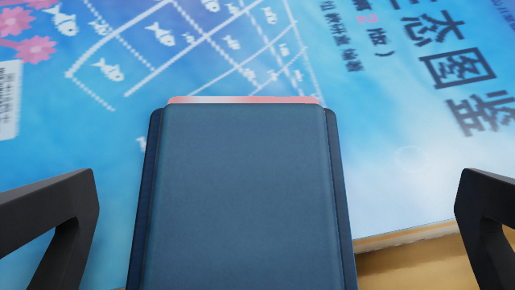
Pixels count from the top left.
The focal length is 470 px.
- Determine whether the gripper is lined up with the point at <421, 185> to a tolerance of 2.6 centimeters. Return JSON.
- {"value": false}
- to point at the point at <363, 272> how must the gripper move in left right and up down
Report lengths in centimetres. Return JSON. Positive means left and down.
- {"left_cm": -2.8, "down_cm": 3.5}
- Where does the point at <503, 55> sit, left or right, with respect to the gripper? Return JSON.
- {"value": "right"}
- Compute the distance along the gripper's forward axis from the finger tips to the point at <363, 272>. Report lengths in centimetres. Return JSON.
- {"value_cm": 0.5}
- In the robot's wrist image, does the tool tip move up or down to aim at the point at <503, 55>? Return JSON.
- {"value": "up"}
